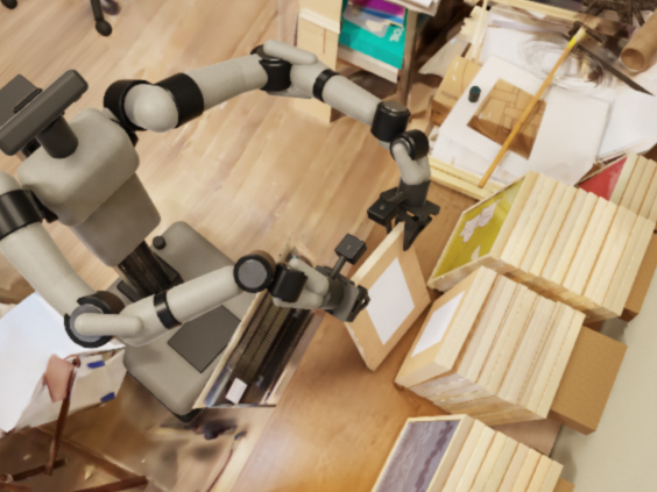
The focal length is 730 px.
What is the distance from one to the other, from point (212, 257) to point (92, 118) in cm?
104.4

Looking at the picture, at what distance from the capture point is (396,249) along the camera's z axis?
1.416 m

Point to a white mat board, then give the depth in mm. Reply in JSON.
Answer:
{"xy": [571, 143], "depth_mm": 1681}

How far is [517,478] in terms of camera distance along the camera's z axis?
1221 millimetres

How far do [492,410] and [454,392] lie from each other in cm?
7.6

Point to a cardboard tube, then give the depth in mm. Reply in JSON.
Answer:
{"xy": [648, 48], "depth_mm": 1777}

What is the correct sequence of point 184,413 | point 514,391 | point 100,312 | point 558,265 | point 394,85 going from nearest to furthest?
point 100,312 → point 514,391 → point 558,265 → point 184,413 → point 394,85

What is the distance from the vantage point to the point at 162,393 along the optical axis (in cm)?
218.9

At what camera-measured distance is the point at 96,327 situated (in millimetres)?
1171

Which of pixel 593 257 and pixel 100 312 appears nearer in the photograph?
pixel 100 312

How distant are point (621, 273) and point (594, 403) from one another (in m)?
0.254

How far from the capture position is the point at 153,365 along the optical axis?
87.28 inches

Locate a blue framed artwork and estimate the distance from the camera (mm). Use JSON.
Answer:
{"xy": [432, 464], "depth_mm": 1282}

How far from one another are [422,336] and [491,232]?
0.875 feet

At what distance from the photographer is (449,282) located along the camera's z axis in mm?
1584

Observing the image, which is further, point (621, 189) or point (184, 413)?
point (184, 413)

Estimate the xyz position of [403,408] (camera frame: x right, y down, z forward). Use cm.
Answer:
(16.1, 35.0, 156.4)

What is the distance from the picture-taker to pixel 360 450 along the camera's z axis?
153.3 centimetres

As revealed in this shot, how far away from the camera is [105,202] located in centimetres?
146.5

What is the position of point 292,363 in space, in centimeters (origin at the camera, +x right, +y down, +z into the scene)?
(-9.8, 32.5, 201.6)
